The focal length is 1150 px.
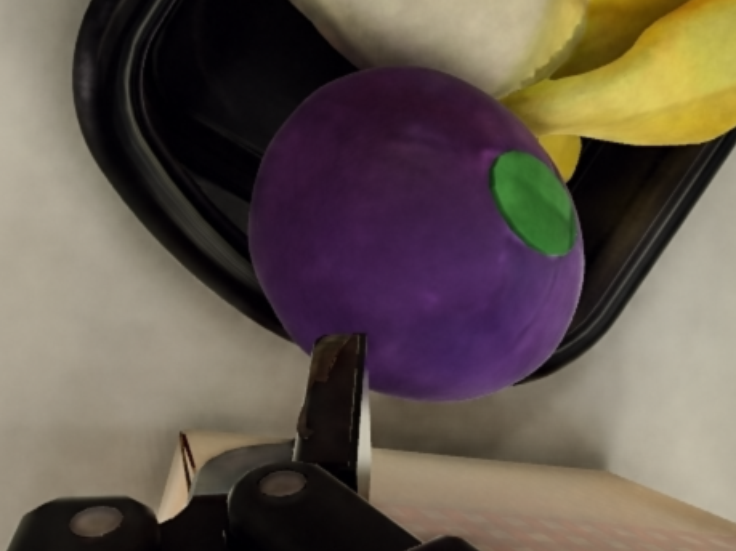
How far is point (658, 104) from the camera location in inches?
9.43

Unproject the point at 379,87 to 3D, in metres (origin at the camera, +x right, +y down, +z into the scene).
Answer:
(0.002, -0.035, 0.215)

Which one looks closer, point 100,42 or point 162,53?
point 100,42

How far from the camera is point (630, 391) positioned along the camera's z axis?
347 millimetres

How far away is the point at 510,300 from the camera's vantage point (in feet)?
0.713

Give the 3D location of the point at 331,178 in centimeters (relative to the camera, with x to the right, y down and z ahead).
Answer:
(-0.7, -1.7, 20.9)

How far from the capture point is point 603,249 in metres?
0.295

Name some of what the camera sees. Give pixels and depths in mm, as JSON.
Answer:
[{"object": "purple fruit", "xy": [427, 242], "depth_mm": 207}]

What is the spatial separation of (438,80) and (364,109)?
0.017m

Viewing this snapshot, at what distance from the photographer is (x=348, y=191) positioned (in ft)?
0.680

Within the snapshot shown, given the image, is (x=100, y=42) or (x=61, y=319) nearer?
(x=100, y=42)

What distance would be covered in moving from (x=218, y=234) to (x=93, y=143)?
0.032m

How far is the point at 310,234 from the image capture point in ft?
0.694

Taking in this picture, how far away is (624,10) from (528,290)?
7.0cm

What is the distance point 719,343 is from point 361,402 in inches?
9.35

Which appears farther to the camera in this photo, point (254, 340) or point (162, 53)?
point (254, 340)

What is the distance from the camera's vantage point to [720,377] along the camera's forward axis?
0.358 m

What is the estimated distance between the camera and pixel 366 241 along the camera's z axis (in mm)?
208
